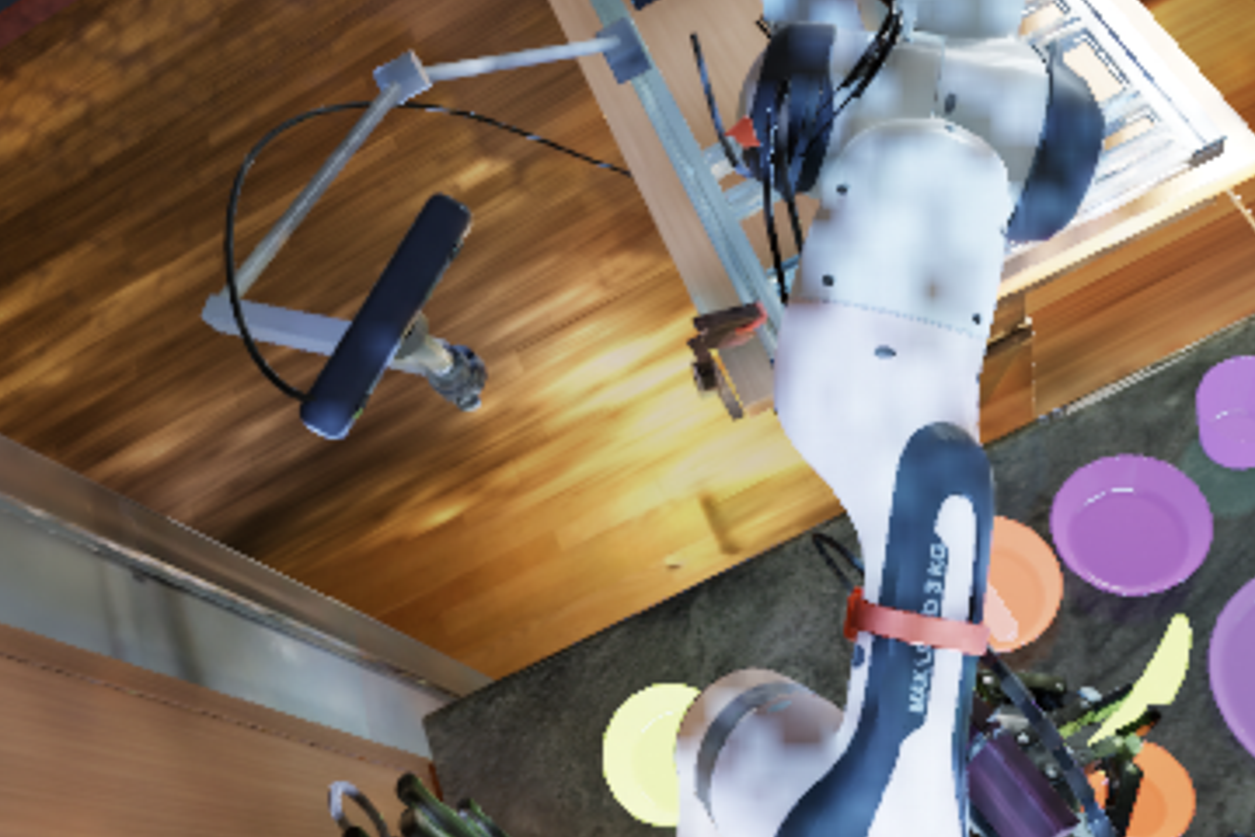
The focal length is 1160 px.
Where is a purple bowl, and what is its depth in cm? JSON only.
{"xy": [1099, 503], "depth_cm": 101.1}
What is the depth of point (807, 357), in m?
0.62
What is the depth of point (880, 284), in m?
0.60
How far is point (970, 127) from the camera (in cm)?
66.6
